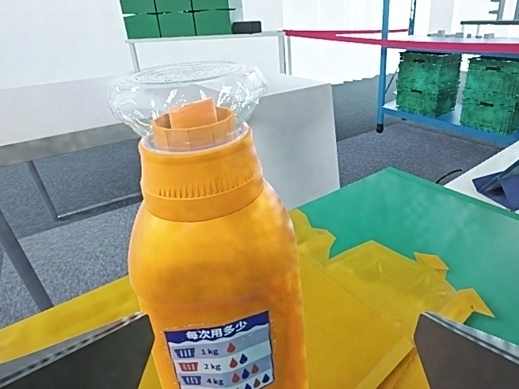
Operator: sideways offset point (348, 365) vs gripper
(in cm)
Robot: right by 6.0 cm
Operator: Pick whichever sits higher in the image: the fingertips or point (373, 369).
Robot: the fingertips
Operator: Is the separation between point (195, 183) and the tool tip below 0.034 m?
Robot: nope
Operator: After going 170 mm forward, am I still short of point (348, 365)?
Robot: nope
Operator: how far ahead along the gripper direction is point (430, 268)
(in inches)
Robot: approx. 10.4 in
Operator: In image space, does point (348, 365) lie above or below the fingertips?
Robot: below
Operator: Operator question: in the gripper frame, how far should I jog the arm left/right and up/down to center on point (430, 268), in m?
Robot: right by 0.191 m; down by 0.261 m
